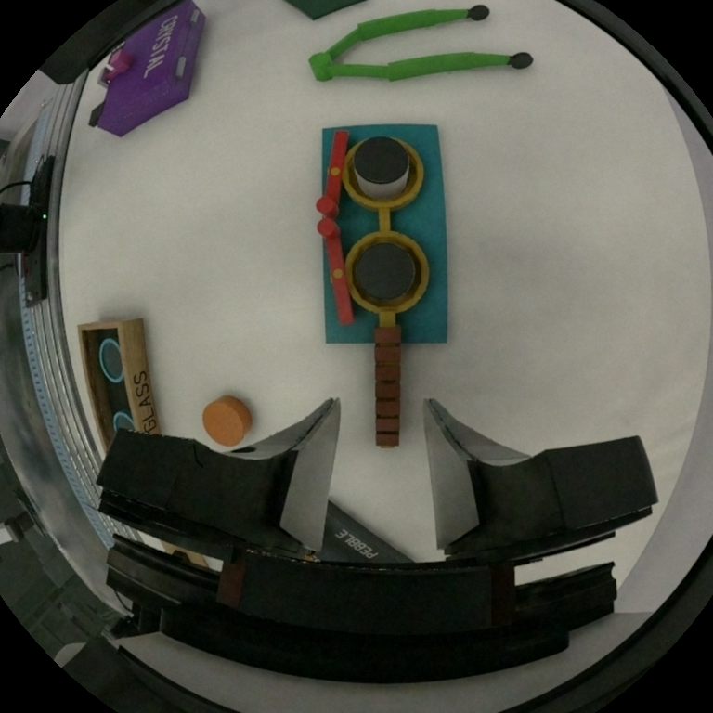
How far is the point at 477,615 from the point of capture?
0.021m

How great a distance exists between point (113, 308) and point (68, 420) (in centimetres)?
20.0

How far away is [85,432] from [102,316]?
165 mm

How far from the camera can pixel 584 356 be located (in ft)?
0.563

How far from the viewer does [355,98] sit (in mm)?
150

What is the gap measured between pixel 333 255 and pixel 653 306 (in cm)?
25.9

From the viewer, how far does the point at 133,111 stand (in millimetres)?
139

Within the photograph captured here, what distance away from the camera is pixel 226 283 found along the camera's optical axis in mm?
188

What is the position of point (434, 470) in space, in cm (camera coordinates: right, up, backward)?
(3.2, -4.6, -11.2)

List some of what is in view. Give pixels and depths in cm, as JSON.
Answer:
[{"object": "lorgnette", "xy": [324, 204], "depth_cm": 14.1}, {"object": "orange cylinder", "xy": [224, 416], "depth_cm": 19.3}]

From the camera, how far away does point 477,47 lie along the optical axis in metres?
0.126

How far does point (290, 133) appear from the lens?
0.160 metres

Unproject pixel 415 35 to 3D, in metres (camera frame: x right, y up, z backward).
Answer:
(0.046, 0.251, -0.129)

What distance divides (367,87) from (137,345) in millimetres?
263

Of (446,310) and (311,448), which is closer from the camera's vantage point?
(311,448)

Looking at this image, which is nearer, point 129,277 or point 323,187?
point 323,187

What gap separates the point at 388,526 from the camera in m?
0.218

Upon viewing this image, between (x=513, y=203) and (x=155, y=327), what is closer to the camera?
(x=513, y=203)
